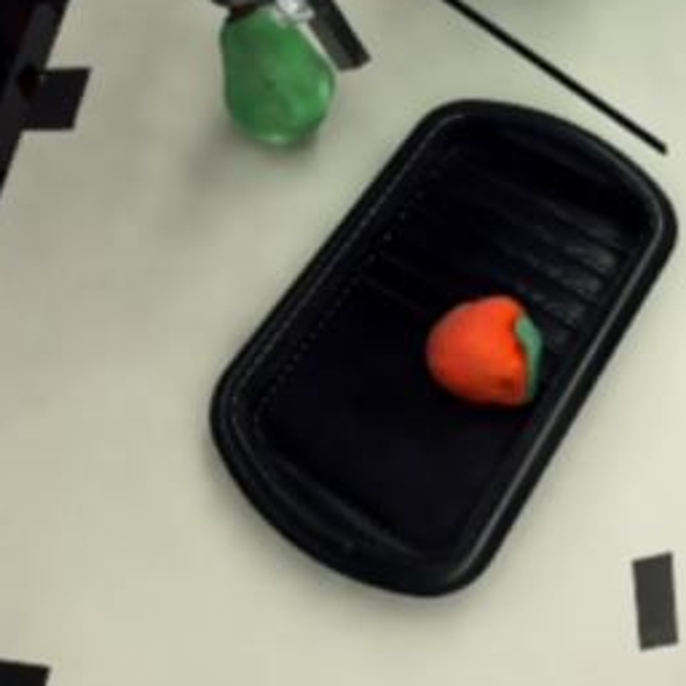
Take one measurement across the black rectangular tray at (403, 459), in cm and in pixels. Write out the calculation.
Physical size ≈ 25.6 cm
Edge pixels: (306, 554), (562, 117)
Size in pixels = √((562 − 306)² + (554 − 117)²) = 506 px
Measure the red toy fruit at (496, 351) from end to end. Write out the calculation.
Physical size ≈ 5.4 cm
Edge pixels: (426, 351), (541, 351)
Size in pixels = 541 − 426 = 115 px
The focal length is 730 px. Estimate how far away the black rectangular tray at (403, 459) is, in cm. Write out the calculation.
Distance = focal length × physical size / size in pixels = 730 × 25.6 / 506 = 36.9 cm
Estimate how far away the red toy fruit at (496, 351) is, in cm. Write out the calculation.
Distance = focal length × physical size / size in pixels = 730 × 5.4 / 115 = 34.3 cm
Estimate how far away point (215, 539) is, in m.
0.35
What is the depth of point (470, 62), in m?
0.47
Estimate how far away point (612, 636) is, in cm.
32.3
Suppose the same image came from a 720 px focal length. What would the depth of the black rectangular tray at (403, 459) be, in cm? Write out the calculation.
Distance = focal length × physical size / size in pixels = 720 × 25.6 / 506 = 36.4 cm
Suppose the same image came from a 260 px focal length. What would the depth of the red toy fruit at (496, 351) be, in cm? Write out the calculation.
Distance = focal length × physical size / size in pixels = 260 × 5.4 / 115 = 12.2 cm
